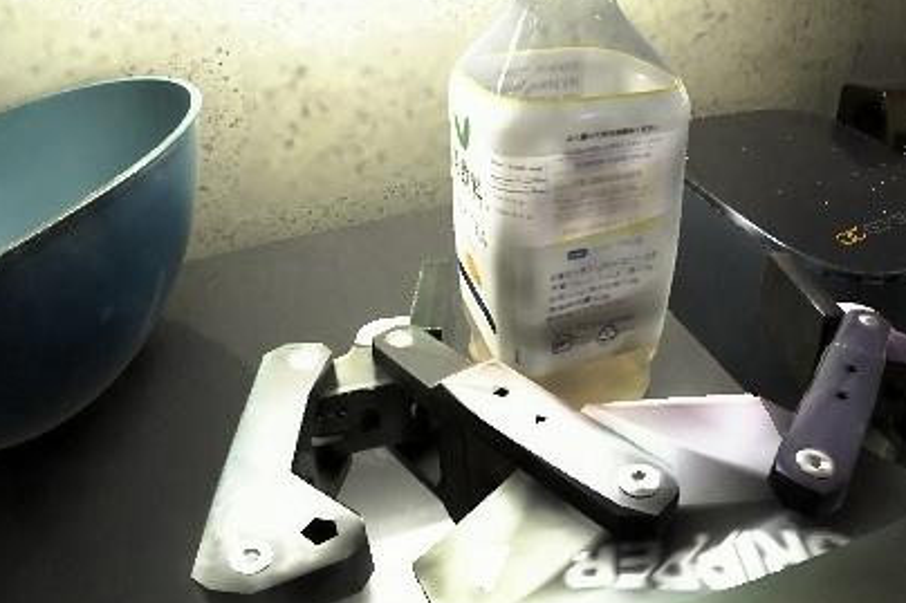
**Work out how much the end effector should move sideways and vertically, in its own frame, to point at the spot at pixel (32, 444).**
You'd move 27.6 centimeters left and 11.6 centimeters down.

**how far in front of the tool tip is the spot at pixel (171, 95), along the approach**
Around 17.9 centimeters to go.

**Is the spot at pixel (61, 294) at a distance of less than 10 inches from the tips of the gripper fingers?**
Yes.

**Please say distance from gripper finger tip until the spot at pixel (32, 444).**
I'd put it at 30.1 centimeters.

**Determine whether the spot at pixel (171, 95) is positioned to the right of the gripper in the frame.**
No.

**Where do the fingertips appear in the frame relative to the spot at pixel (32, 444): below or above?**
The fingertips appear above the spot at pixel (32, 444) in the frame.

